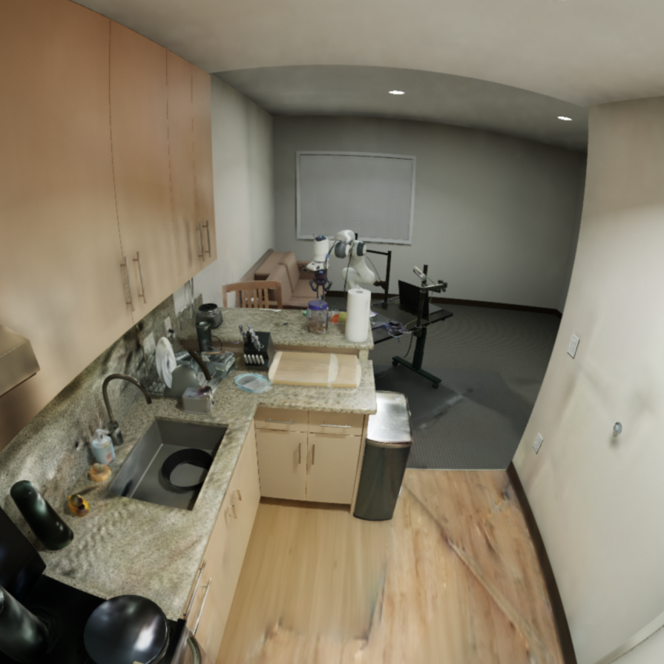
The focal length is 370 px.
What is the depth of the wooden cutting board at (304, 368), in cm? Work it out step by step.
Real span ≈ 49.4 cm
Opposite edges: (270, 367), (361, 371)
Span in pixels = √((361 - 270)² + (371 - 367)²) = 91 px
Distance from the camera = focal length · real span / span in pixels = 370 · 49.4 / 91 = 200.9 cm
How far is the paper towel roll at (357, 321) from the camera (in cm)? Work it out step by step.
Real span ≈ 30.3 cm
Opposite edges: (356, 342), (359, 288)
Span in pixels = √((359 - 356)² + (342 - 288)²) = 54 px
Distance from the camera = focal length · real span / span in pixels = 370 · 30.3 / 54 = 207.6 cm
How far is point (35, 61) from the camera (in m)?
0.53
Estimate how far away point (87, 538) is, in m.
1.05
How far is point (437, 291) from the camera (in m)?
2.48
